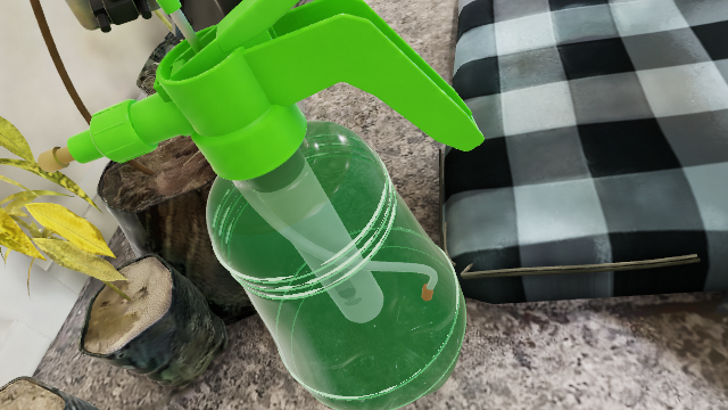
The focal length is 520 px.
Q: How far away does the small plant bag at [167, 344] sit from the point where this was shot?
a: 0.547 m b: 0.337 m
A: b: 0.337 m
Q: Tell me the distance from the camera to pixel [514, 219].
a: 1.351 m b: 0.667 m c: 0.329 m
A: c: 0.329 m
Q: what depth is the green sprayer bottle at [336, 312] at
a: 0.130 m b: 0.042 m c: 0.228 m d: 0.074 m
A: c: 0.228 m
Q: Pixel [130, 174] is how far from the camera?
a: 0.397 m b: 0.736 m
A: a: 0.397 m
Q: Which object has the greater depth, pixel [515, 271] or pixel [323, 81]?
a: pixel [515, 271] b: pixel [323, 81]
A: a: pixel [515, 271]
Q: Which is nearer to us in this shot, pixel [472, 186] or pixel [228, 132]?
a: pixel [472, 186] b: pixel [228, 132]
A: b: pixel [228, 132]
Q: Pixel [363, 70] is how far from the camera?
a: 0.186 m b: 0.104 m c: 0.597 m d: 0.333 m
A: a: 0.186 m
Q: The small plant bag at [167, 344] is how far from the green sprayer bottle at [336, 312]?
a: 0.110 m b: 0.165 m
A: b: 0.165 m
